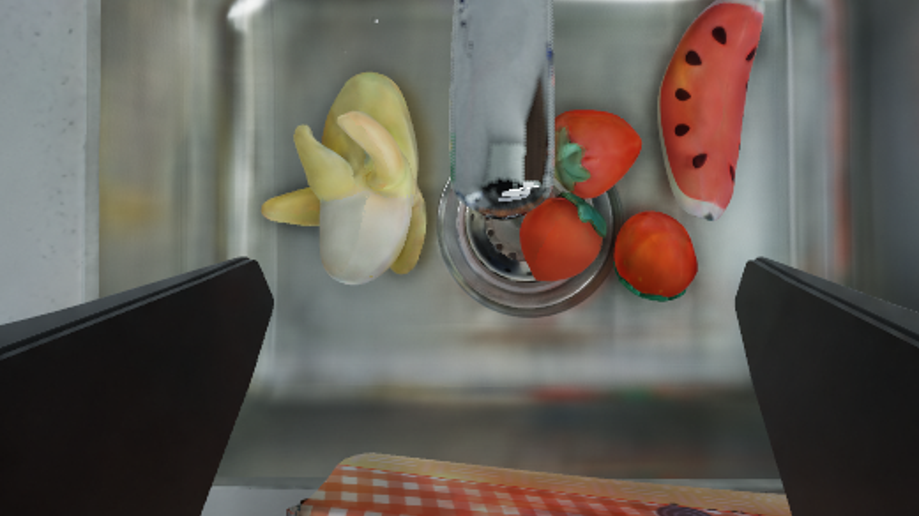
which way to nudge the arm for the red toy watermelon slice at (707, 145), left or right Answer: right
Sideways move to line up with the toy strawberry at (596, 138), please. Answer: right 4.0 centimeters
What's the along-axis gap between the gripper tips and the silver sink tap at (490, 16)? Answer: 8.3 centimeters
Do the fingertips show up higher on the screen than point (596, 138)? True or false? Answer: false
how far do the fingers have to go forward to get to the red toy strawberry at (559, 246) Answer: 21.0 centimeters
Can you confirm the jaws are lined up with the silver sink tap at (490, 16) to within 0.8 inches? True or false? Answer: true
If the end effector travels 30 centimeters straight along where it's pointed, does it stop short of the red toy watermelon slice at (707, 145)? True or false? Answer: false
